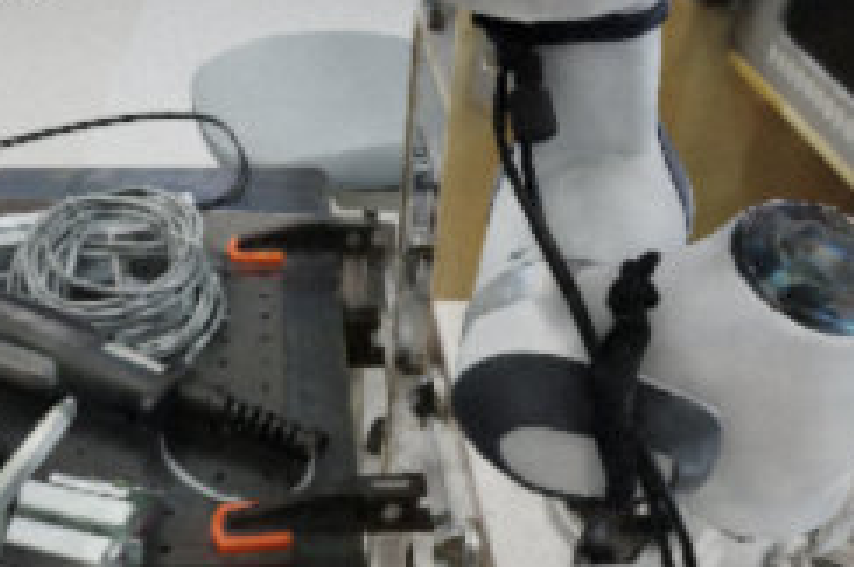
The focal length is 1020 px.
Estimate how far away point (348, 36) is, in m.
1.72
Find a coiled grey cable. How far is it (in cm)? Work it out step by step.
Position in the image: (183, 271)
Edges: (39, 217), (212, 299)
Size in the image = √((212 - 39)² + (299 - 217)²) = 191 px
True size ≈ 12.2 cm
Distance from the camera = focal length · true size / size in the image = 1020 · 12.2 / 191 = 65.2 cm
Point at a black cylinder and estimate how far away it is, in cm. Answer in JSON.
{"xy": [19, 351], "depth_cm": 55.9}
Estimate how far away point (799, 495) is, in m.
0.42
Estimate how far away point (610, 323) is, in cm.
39.0
